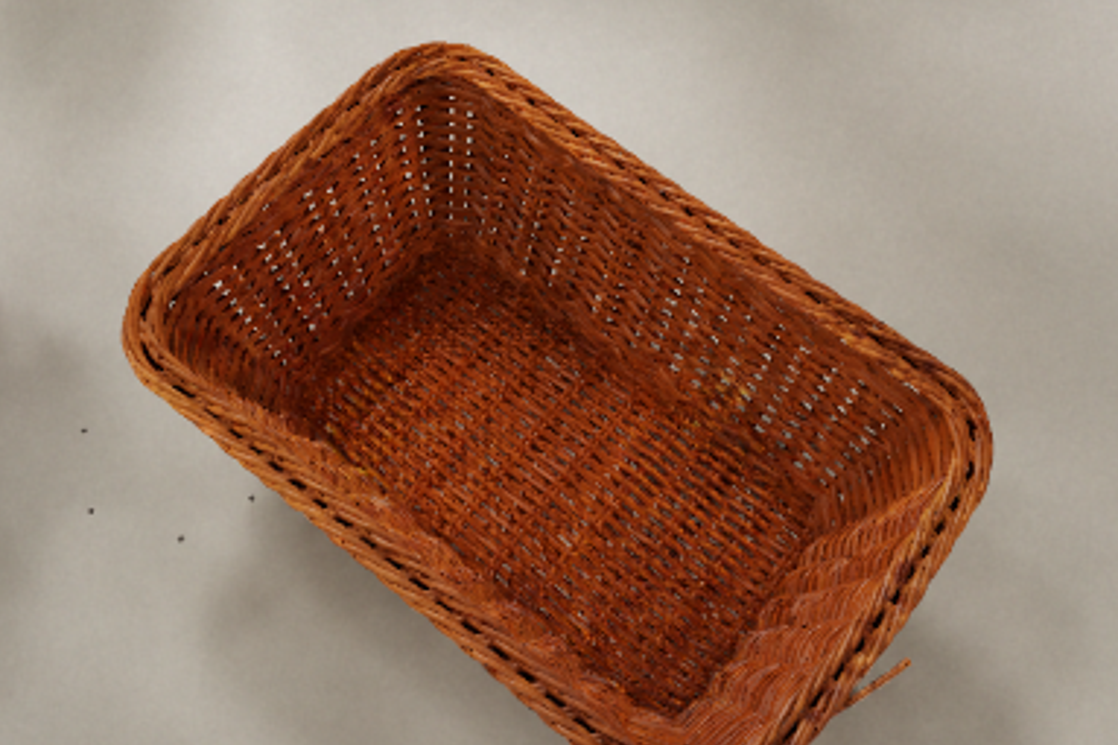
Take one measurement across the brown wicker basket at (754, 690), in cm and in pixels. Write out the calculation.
Real size ≈ 19.5 cm
Edges: (408, 606), (735, 222)
Apparent size = √((735 - 408)² + (606 - 222)²) = 504 px
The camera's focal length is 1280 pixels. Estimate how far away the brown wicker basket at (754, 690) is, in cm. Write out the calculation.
Depth = focal length · real size / apparent size = 1280 · 19.5 / 504 = 49.5 cm
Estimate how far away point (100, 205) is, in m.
0.61
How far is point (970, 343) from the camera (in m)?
0.59
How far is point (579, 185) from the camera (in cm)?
53.1
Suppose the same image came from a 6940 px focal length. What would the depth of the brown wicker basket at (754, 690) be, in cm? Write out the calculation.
Depth = focal length · real size / apparent size = 6940 · 19.5 / 504 = 268.5 cm
